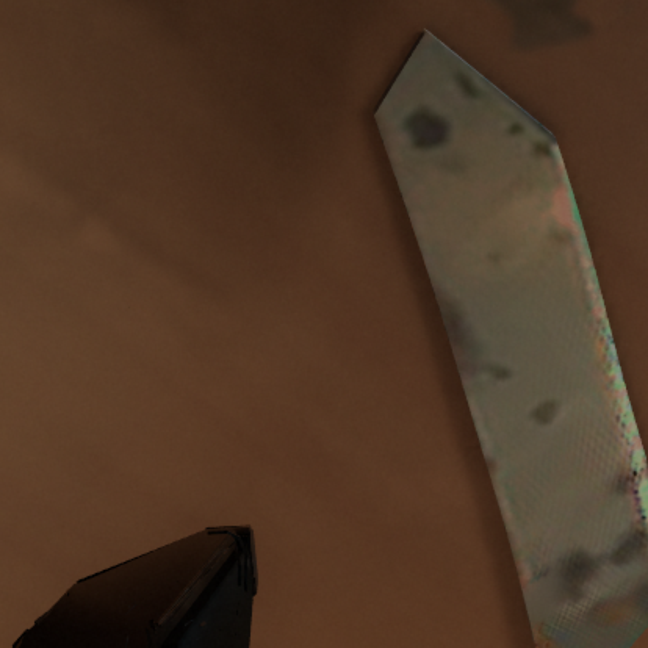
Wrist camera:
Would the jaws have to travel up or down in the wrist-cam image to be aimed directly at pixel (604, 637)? down
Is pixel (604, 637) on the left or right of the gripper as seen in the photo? right
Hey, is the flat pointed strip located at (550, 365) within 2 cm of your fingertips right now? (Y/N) N
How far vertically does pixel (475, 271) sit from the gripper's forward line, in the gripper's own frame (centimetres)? 0.6 up
